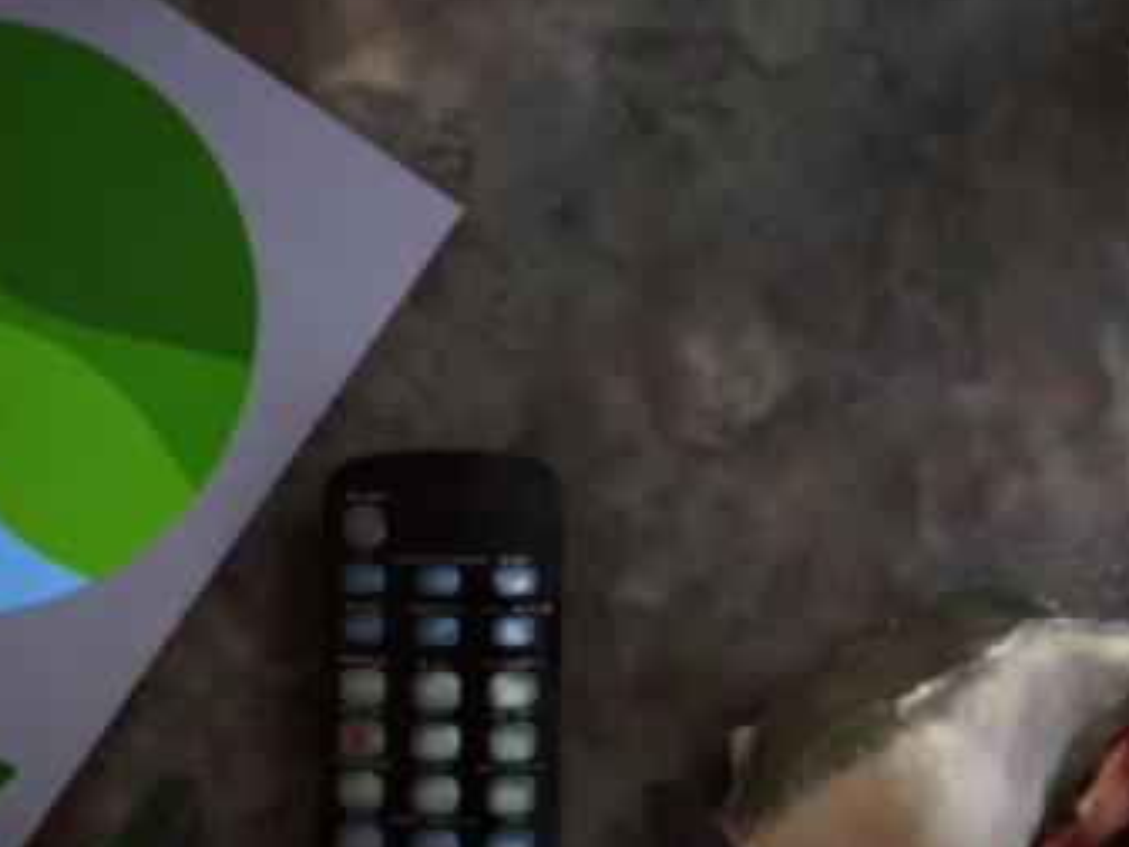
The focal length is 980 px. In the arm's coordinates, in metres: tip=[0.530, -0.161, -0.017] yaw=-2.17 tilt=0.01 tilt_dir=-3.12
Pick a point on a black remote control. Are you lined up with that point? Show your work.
Black remote control: at (468, 751)
Where the gripper would land: (430, 740)
Offset right in the image ≈ 0.008 m
Offset up in the image ≈ -0.002 m
Image right, in the arm's axes = (cos(yaw), sin(yaw)) = (cos(-2.17), sin(-2.17)) = (-0.564, -0.826)
Image up, in the arm's axes = (-sin(yaw), cos(yaw)) = (0.826, -0.564)
Move = offset right × image right + offset up × image up = 0.008 × (-0.564, -0.826) + (-0.002) × (0.826, -0.564) = (-0.006, -0.005) m
New position = tip + move = (0.530, -0.161) + (-0.006, -0.005) = (0.524, -0.166) m
Distance to move = √((-0.006)² + (-0.005)²) = 0.008 m
Lined up (within 0.02 m)? 0.008 < 0.02, so yes
